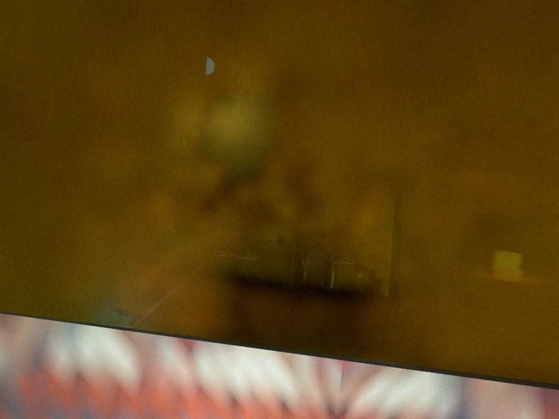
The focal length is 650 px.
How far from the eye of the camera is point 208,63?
2559mm

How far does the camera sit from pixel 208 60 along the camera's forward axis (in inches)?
100.69

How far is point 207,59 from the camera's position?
8.388 ft
